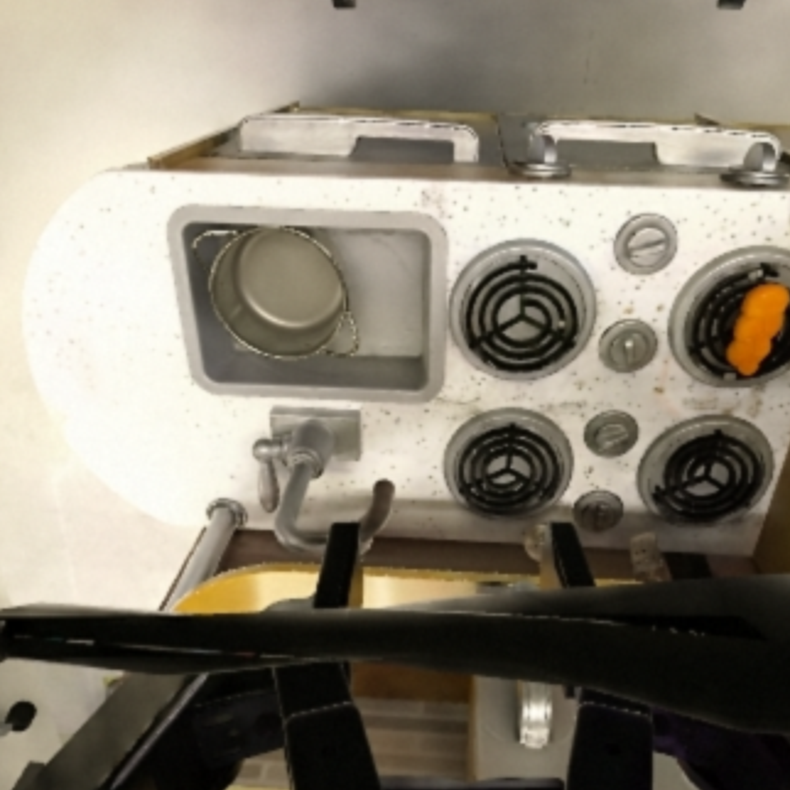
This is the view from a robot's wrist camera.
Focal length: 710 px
Prompt: Which one is deeper in the image, the tap spout @ (298, 540) or the silver pot @ (266, 283)?
A. the silver pot
B. the tap spout
Response: A

Prompt: Set the gripper width for the silver pot @ (266, 283): how wide is it?
A. 133 millimeters
B. 77 millimeters
Response: A

